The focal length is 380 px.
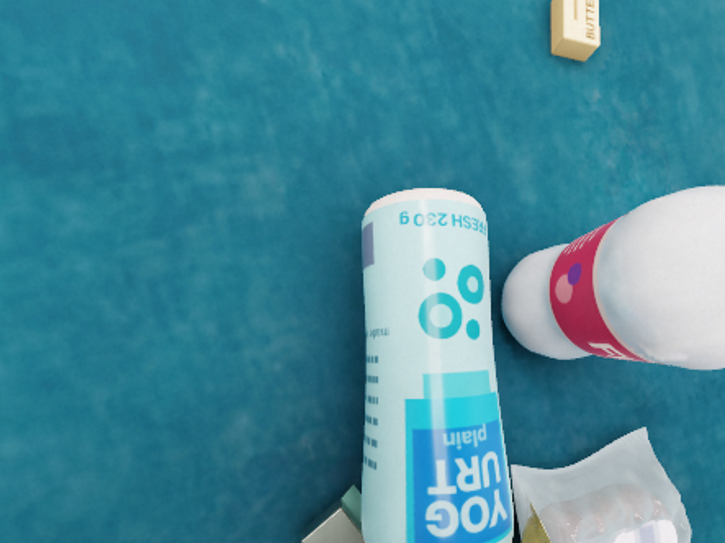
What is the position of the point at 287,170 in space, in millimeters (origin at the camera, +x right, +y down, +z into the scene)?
(-38, -53, 217)

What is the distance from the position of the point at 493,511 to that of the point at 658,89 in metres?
0.299

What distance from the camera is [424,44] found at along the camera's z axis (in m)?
0.241

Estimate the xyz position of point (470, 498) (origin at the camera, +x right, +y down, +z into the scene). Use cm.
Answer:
(4.1, 8.4, 13.2)

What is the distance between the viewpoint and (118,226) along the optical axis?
20.3cm

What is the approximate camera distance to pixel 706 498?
205 mm

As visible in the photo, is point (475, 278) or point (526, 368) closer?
point (475, 278)

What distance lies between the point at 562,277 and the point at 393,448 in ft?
0.323

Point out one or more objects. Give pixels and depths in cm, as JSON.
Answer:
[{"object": "small block", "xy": [573, 13], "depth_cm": 24.0}]

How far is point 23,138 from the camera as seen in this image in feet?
0.678

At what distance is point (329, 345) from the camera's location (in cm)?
20.1

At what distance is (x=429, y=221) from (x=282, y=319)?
0.307 ft

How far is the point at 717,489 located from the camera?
0.206m

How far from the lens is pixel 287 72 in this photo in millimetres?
228

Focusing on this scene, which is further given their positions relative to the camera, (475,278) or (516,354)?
(516,354)

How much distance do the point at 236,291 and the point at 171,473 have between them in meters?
0.089

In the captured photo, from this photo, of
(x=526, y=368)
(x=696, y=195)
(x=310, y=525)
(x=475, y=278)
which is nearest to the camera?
(x=696, y=195)

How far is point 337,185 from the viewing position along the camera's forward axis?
21.8 centimetres
